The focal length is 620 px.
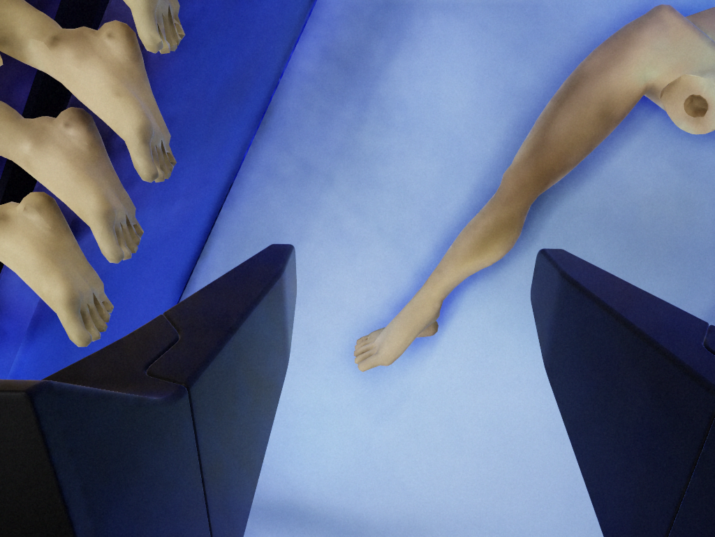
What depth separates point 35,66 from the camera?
156 millimetres

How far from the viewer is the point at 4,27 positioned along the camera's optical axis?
153mm

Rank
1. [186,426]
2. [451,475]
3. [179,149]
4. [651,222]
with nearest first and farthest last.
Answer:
[186,426] → [179,149] → [651,222] → [451,475]

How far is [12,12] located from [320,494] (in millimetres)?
228

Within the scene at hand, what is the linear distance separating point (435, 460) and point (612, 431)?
208mm

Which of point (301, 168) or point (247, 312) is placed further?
point (301, 168)

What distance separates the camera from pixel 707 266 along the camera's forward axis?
9.94 inches

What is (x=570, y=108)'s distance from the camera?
0.742 feet

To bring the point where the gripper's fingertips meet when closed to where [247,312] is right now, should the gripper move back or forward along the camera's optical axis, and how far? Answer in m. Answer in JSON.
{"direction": "back", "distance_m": 0.033}

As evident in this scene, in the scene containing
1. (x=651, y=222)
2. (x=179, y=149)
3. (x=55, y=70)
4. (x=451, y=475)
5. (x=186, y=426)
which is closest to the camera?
(x=186, y=426)

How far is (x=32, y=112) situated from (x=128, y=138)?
0.77 metres

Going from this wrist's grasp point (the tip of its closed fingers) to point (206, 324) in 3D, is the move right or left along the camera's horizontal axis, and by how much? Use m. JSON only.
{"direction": "left", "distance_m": 0.029}

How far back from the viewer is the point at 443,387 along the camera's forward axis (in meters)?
0.28

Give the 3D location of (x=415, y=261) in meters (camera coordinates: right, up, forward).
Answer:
(0.025, 0.003, 0.269)

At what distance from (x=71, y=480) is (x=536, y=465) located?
26.2 cm

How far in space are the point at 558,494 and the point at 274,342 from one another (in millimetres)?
226

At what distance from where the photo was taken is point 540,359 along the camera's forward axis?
26.7 cm

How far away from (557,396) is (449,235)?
17.0 cm

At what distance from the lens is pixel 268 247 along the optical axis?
0.10 meters

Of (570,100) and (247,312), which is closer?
(247,312)

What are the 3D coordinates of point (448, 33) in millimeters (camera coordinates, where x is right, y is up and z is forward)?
(37, 97, 254)

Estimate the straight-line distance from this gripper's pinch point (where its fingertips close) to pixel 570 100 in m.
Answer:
0.15

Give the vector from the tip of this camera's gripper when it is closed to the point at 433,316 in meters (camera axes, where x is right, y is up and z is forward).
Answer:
(0.021, -0.019, 0.144)

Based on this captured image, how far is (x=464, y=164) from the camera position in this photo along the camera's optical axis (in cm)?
26.0

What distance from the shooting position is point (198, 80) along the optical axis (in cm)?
21.2

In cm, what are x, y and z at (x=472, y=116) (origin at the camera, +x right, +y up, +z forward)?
(4.8, 6.3, 25.7)
